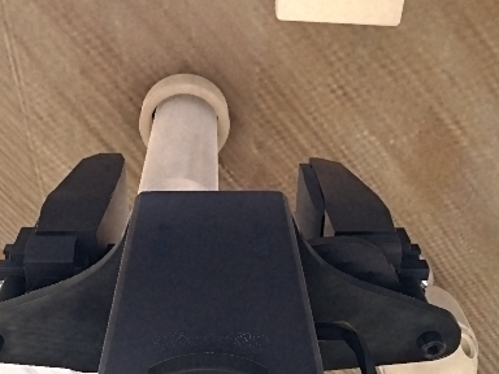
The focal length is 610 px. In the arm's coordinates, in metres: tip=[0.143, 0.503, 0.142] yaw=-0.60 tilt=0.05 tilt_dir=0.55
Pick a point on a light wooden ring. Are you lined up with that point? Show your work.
Light wooden ring: at (168, 87)
Where the gripper would land: (207, 72)
Offset right in the image ≈ -0.018 m
Offset up in the image ≈ -0.002 m
Image right, in the arm's axes = (cos(yaw), sin(yaw)) = (cos(-0.60), sin(-0.60)) = (0.825, -0.565)
Image up, in the arm's axes = (-sin(yaw), cos(yaw)) = (0.565, 0.825)
Move = offset right * image right + offset up * image up = -0.018 * (0.825, -0.565) + (-0.002) * (0.565, 0.825) = (-0.016, 0.009) m
Target = tip + move = (0.143, 0.503) + (-0.016, 0.009) = (0.127, 0.512) m
Distance to move = sqrt((-0.016)^2 + 0.009^2) = 0.018 m
Lined up (within 0.02 m)? 0.018 < 0.02, so yes
